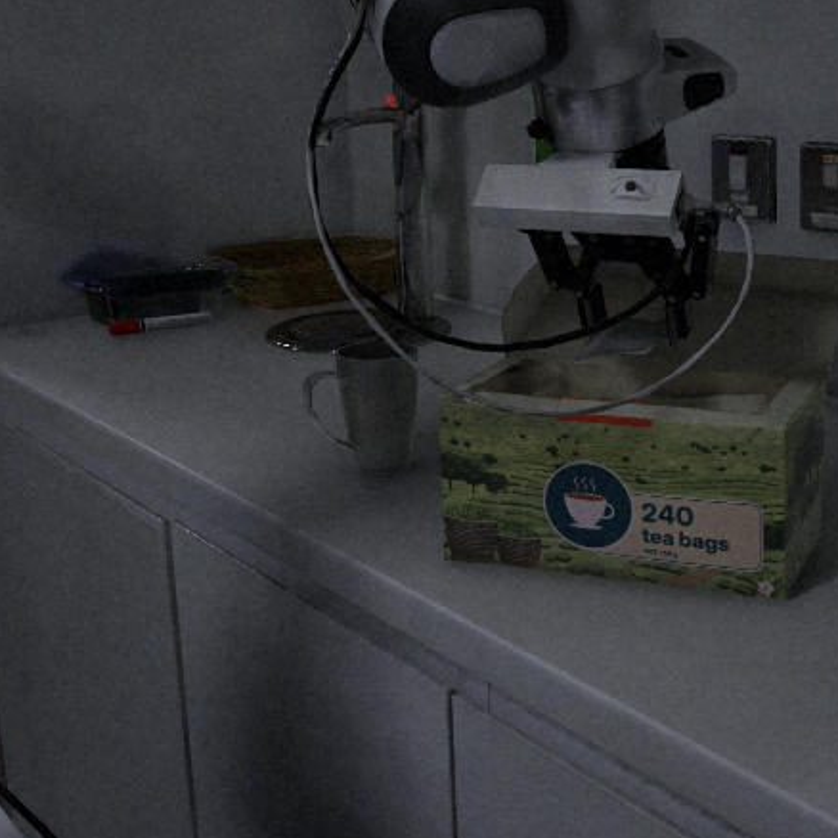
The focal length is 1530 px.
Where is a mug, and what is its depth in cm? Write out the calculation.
Pixel: (381, 429)
Opposite edges: (337, 369), (413, 445)
Size in pixels = sqrt((413 - 337)**2 + (445 - 369)**2) = 107 px
True size ~ 9.3 cm
Depth = focal length * true size / size in pixels = 1530 * 9.3 / 107 = 133.0 cm
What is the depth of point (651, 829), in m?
0.89
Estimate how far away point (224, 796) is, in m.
1.40
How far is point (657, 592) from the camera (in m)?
1.04
